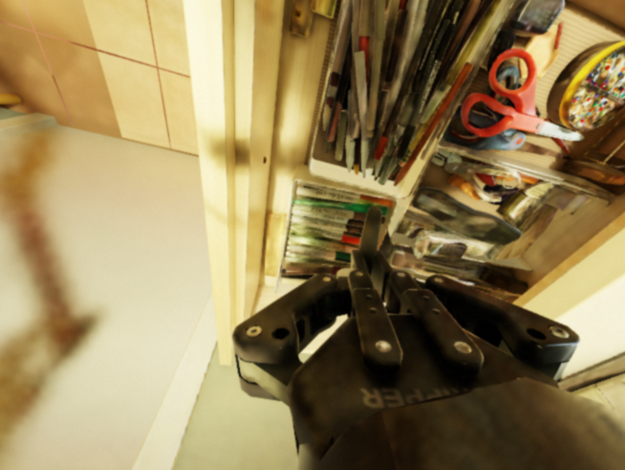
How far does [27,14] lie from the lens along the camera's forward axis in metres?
0.854

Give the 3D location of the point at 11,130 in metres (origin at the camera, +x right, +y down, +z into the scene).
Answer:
(-1.002, -0.337, 0.896)

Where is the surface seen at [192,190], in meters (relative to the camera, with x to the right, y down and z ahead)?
(-0.415, -0.147, 0.873)

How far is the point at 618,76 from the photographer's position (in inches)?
9.26

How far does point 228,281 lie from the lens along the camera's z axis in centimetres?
26.5

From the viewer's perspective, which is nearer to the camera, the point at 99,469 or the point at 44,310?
the point at 99,469

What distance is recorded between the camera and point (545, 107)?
281 millimetres

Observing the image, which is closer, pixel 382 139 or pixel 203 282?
pixel 382 139

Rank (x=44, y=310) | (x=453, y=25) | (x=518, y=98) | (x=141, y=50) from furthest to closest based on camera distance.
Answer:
1. (x=141, y=50)
2. (x=44, y=310)
3. (x=518, y=98)
4. (x=453, y=25)

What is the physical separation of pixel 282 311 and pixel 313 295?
1.9 centimetres

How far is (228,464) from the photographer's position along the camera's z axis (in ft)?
1.022

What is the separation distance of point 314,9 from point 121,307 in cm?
57.9

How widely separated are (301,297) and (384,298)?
59mm

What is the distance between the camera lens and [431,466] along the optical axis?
0.028 metres

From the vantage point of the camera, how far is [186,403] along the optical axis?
35.0 cm

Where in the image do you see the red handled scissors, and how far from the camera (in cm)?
(534, 124), 27.0 cm

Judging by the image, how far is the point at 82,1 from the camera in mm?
826

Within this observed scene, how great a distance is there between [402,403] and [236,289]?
27.6cm
